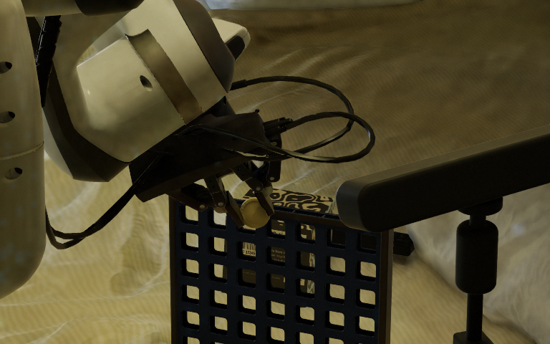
So how far is the spot at pixel x=275, y=226 from the spot at pixel x=323, y=299? (in metres) Round it.
=> 0.3 m.
Answer this for the image: the spot at pixel x=323, y=299 closer to the camera than the spot at pixel x=249, y=106? (yes/no)
=> Yes.
How far into the scene is the spot at pixel x=335, y=274, counting from the camera? (in metres) Round it.
=> 1.7 m.
Hey, which is nearer the camera, the spot at pixel x=169, y=1 or the spot at pixel x=146, y=308?
=> The spot at pixel x=169, y=1.
